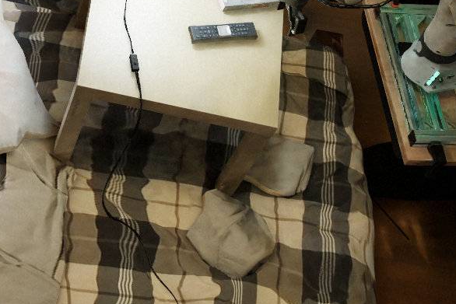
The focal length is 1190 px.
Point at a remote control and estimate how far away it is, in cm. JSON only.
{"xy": [205, 36], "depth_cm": 324.5}
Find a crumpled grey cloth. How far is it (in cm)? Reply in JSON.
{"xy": [238, 241], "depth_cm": 338.7}
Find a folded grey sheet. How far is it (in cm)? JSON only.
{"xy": [20, 237], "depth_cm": 325.6}
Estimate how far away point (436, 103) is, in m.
3.579
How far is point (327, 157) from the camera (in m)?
3.642
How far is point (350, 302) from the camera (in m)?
3.446
